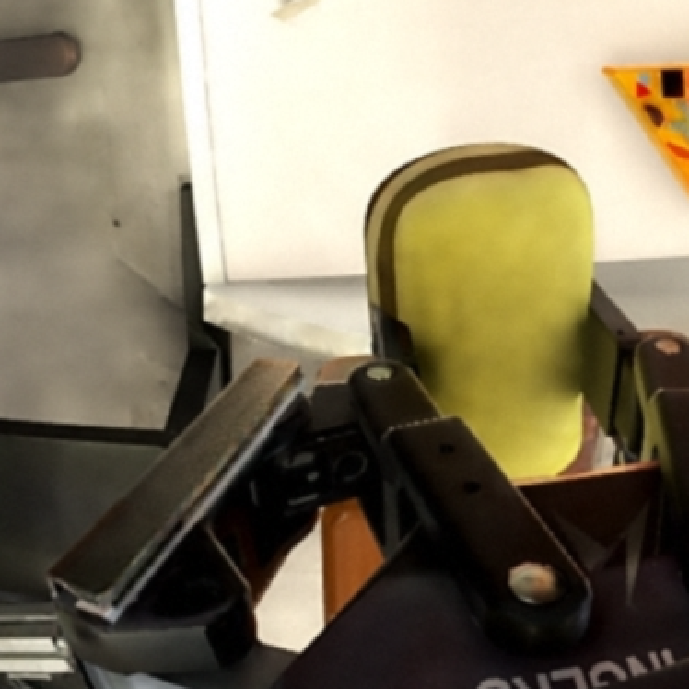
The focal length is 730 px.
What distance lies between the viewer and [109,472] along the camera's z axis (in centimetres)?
46.9

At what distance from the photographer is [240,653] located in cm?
8.1

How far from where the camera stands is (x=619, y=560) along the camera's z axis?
3.30 inches

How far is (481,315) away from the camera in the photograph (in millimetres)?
141

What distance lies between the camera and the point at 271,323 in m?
0.26

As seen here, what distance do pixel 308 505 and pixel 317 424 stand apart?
0.01 meters

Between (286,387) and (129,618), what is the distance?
1.94 inches

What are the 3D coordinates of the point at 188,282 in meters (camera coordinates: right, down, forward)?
(-0.242, -0.094, 1.121)

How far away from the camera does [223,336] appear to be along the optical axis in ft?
3.80

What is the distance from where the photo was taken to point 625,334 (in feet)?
0.45

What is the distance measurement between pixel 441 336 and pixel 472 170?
1.33 inches

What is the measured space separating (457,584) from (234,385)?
51mm

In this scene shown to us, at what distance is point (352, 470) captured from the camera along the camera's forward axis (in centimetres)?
12.6

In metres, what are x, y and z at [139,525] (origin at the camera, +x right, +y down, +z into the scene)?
(-0.025, 0.023, 0.086)

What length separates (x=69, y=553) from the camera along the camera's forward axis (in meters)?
0.08

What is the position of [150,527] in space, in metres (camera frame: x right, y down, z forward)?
(-0.023, 0.023, 0.086)

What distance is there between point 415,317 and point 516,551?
73 millimetres

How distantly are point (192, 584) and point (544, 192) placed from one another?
0.10 meters
